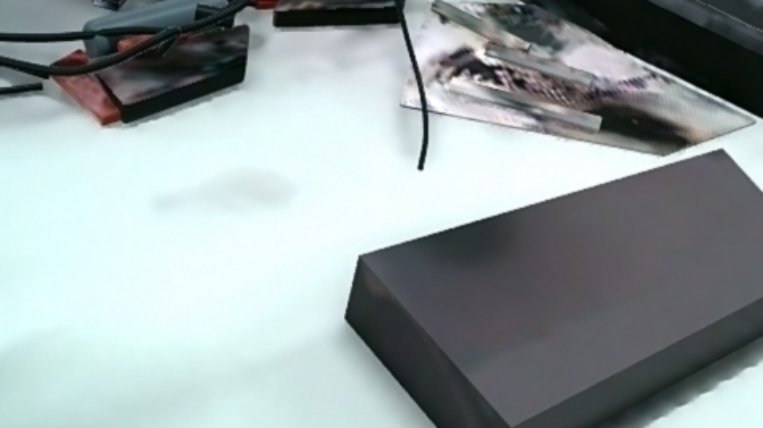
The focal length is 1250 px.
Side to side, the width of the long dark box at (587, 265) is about 0.118 m.
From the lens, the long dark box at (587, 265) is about 0.657 m away.
